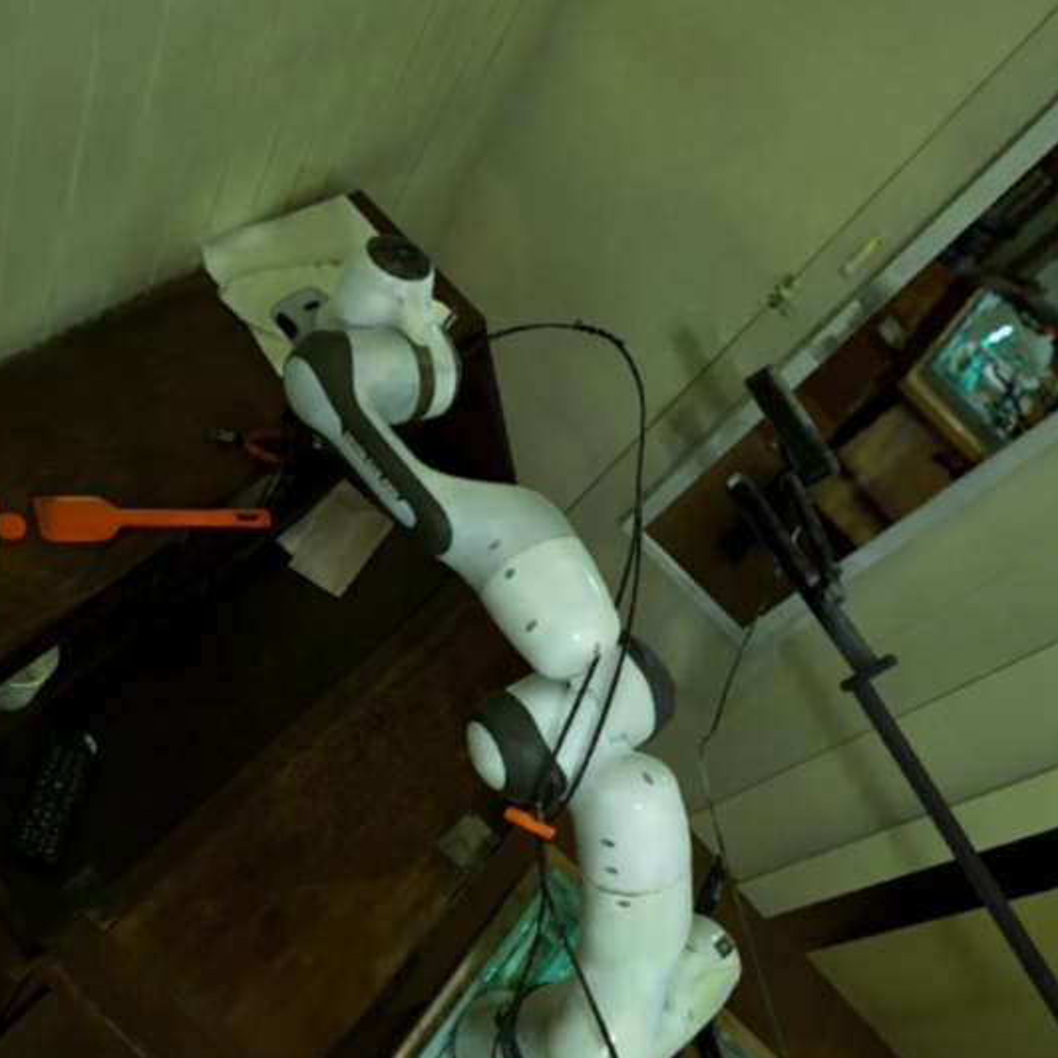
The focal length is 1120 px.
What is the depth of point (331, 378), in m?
1.050
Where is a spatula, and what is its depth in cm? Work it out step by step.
Pixel: (48, 510)
Edges: (37, 519), (270, 519)
Apparent size = 270 - 37 = 233 px
True size: about 25.8 cm
Depth = focal length * true size / apparent size = 1120 * 25.8 / 233 = 124.0 cm
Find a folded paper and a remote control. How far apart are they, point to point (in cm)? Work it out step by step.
Folded paper: at (333, 539), depth: about 168.5 cm
Remote control: at (50, 832), depth: about 130.4 cm
Difference in the image plane: about 45.9 cm
Depth difference = 168.5 - 130.4 = 38.1 cm
Straight-line distance = sqrt(difference in the image plane^2 + depth difference^2) = sqrt(45.9^2 + 38.1^2) = 59.7 cm
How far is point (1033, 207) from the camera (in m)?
1.512
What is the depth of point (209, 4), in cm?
109.4
